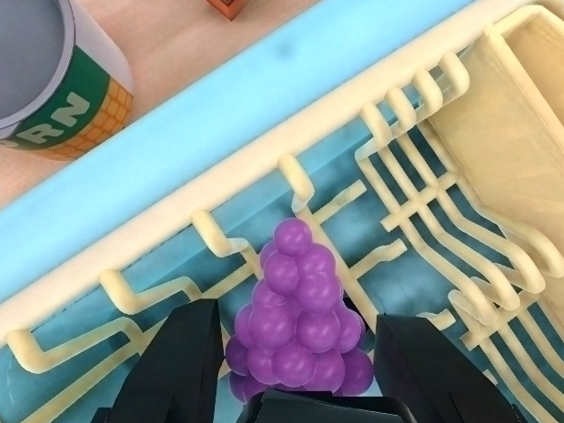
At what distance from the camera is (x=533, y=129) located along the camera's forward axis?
0.303 feet

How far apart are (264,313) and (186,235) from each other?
31 millimetres

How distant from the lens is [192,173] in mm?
93

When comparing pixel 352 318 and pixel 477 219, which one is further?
pixel 477 219

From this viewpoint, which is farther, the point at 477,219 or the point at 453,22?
the point at 477,219

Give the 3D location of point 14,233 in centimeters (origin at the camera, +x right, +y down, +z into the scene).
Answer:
(-6.6, 0.5, 9.2)

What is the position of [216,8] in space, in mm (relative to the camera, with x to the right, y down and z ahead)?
(-31, -96, 178)

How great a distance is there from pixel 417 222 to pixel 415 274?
0.066ft

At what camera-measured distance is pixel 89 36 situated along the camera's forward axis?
0.14m

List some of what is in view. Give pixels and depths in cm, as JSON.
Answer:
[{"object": "yellow dish rack", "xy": [507, 163], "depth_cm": 10.8}, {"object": "purple grapes", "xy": [310, 345], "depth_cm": 9.2}]

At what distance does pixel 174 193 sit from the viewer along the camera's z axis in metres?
0.09

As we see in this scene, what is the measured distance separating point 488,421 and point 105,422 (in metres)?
0.08

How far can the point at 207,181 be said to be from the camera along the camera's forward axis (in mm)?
86

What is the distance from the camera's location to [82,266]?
8.5cm

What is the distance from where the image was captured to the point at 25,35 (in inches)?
5.14

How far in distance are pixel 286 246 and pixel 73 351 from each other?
62mm

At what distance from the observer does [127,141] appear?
0.307 ft

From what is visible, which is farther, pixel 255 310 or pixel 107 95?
pixel 107 95
